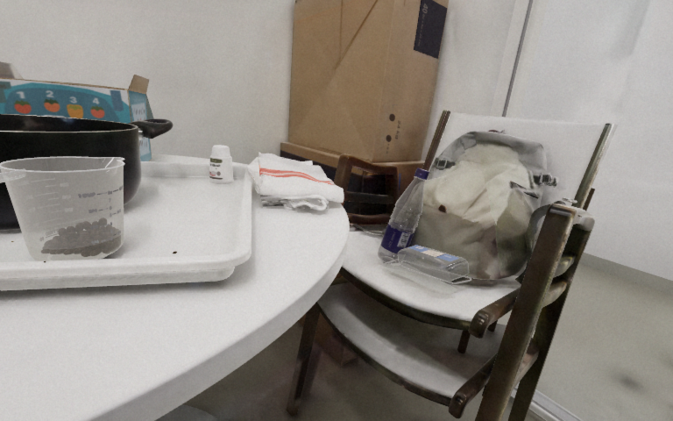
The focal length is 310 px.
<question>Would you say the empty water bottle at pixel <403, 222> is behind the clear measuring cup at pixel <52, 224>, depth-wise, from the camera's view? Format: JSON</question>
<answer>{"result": true}</answer>
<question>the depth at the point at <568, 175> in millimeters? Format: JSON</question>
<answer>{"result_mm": 781}</answer>
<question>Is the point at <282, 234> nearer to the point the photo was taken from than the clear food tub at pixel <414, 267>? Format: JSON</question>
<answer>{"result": true}</answer>
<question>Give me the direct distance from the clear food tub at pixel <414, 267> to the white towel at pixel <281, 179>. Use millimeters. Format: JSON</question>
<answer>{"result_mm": 344}</answer>
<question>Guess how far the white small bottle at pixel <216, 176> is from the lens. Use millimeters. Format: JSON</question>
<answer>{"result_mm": 601}</answer>
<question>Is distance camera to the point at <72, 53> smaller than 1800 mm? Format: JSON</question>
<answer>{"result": true}</answer>
